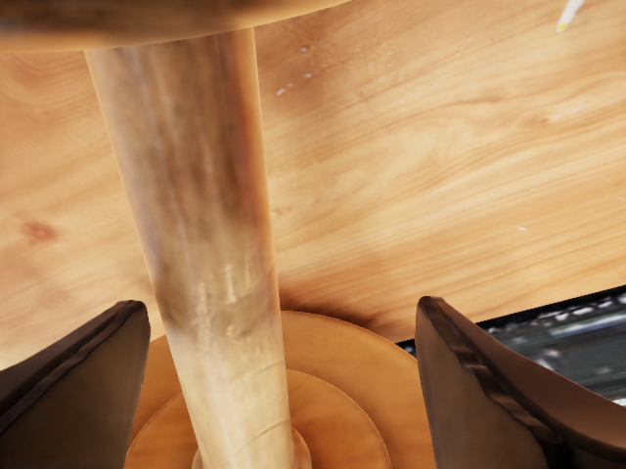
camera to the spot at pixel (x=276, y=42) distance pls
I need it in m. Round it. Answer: 0.18
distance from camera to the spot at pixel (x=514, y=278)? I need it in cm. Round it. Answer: 23
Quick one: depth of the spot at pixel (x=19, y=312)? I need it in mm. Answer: 308
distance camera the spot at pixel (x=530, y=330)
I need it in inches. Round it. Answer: 10
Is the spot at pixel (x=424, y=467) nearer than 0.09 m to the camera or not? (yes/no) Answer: no
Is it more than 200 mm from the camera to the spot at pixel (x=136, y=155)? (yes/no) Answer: no
